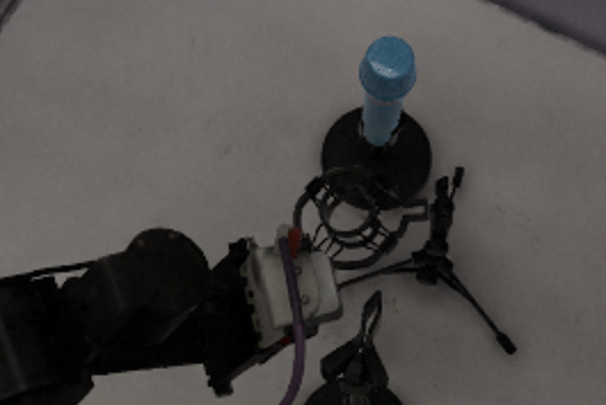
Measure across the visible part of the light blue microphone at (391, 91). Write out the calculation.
Actual span: about 3.6 cm
Edge pixels: (364, 91), (409, 91)
Span in pixels = 409 - 364 = 45 px
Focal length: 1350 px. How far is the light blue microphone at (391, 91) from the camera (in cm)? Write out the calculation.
Depth = focal length * actual span / span in pixels = 1350 * 3.6 / 45 = 108.0 cm
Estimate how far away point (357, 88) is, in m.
1.452
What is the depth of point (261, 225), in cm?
140.0
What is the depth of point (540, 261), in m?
1.377
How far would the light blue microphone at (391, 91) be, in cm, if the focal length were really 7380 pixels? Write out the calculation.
Depth = focal length * actual span / span in pixels = 7380 * 3.6 / 45 = 590.4 cm
